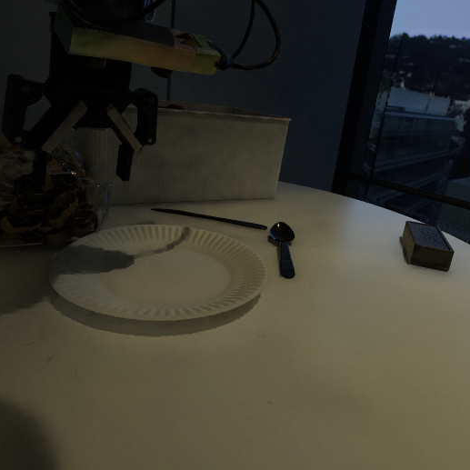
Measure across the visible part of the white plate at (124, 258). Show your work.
True span ≈ 21.9 cm
Edge pixels: (49, 272), (268, 272)
Span in the image = 268 − 49 = 219 px
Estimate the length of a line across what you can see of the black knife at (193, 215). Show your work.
True span ≈ 18.7 cm
Edge pixels: (154, 208), (267, 228)
Span in the image = √((267 − 154)² + (228 − 208)²) = 115 px
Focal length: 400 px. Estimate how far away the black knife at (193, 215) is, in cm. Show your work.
Depth = focal length × true span ÷ span in the image = 400 × 18.7 ÷ 115 = 65.0 cm
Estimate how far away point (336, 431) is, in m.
0.257
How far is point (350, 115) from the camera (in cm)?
194.8
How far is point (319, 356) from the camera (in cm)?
32.9
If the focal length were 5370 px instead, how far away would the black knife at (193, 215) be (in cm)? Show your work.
Depth = focal length × true span ÷ span in the image = 5370 × 18.7 ÷ 115 = 873.2 cm
